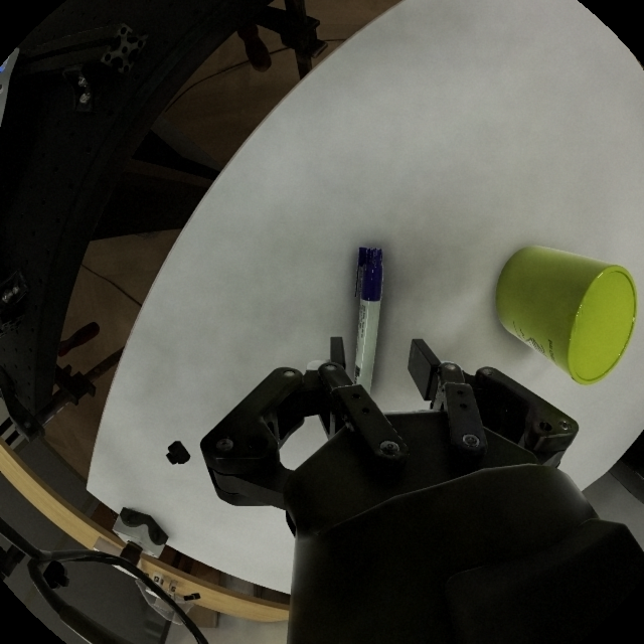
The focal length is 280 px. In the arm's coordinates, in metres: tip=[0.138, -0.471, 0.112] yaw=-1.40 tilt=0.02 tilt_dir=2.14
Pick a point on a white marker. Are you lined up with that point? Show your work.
White marker: pixel (369, 322)
Where the gripper would land: (369, 329)
Gap right in the image ≈ 0.000 m
Gap up in the image ≈ 0.005 m
Image right, in the arm's axes = (cos(yaw), sin(yaw)) = (cos(-1.40), sin(-1.40)) = (0.170, -0.985)
Image up, in the arm's axes = (-sin(yaw), cos(yaw)) = (0.985, 0.170)
Move = gap right × image right + gap up × image up = 0.000 × (0.170, -0.985) + 0.005 × (0.985, 0.170) = (0.005, 0.001) m
Target = tip + move = (0.138, -0.471) + (0.005, 0.001) = (0.143, -0.470) m
Length of the move = √(0.005² + 0.001²) = 0.005 m
Lined up (within 0.02 m)? 0.005 < 0.02, so yes
